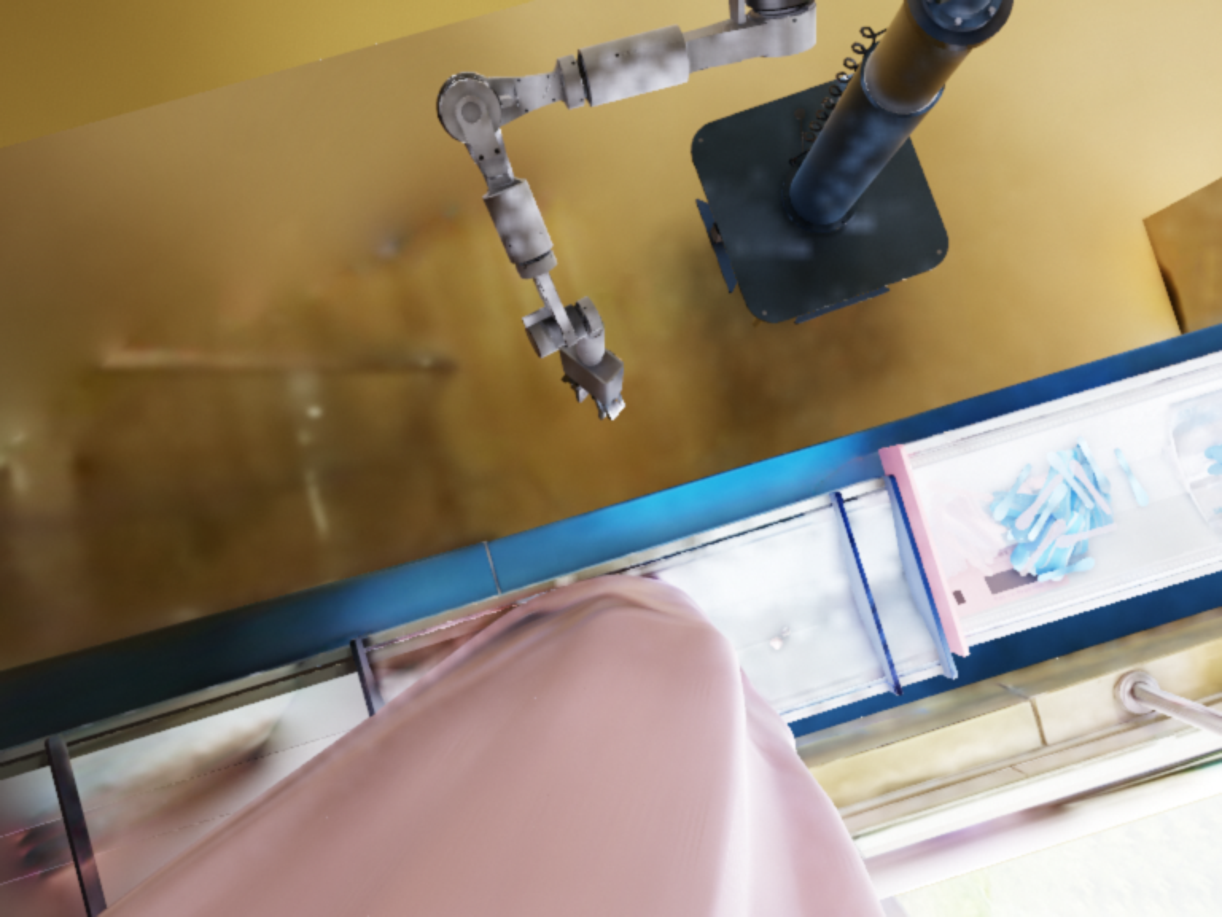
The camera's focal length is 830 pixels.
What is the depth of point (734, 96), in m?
2.30
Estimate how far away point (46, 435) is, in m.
2.22
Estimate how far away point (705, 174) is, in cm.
203.9
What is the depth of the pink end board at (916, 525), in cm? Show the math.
Physical span ~ 38.3 cm
Edge pixels: (890, 447), (959, 654)
Span in pixels = sqrt((959 - 890)**2 + (654 - 447)**2) = 218 px
Depth = focal length * physical span / span in pixels = 830 * 38.3 / 218 = 145.8 cm
